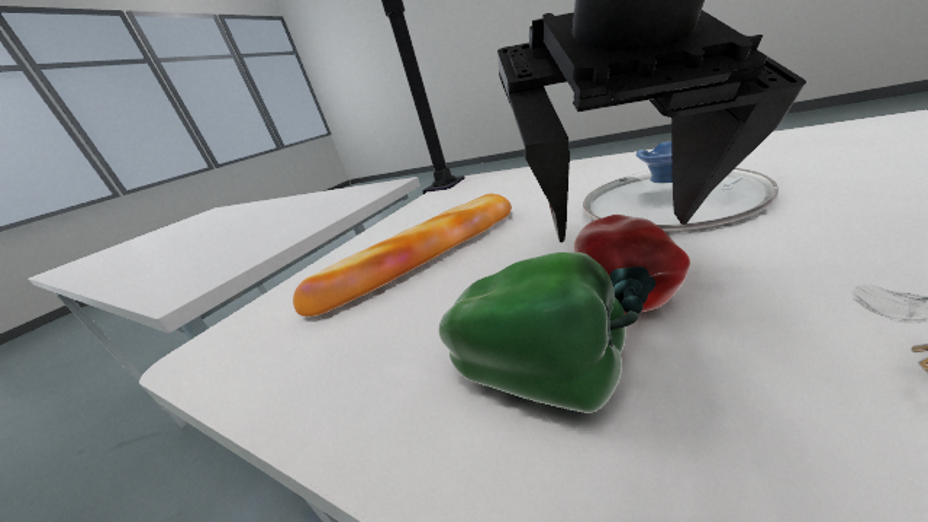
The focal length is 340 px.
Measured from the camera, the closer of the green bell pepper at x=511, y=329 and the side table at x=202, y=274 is the green bell pepper.
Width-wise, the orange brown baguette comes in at 4.1 cm.
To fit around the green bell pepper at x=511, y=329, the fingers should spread 8.9 cm.
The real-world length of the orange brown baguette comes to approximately 26.6 cm.
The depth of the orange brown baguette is 34.4 cm.
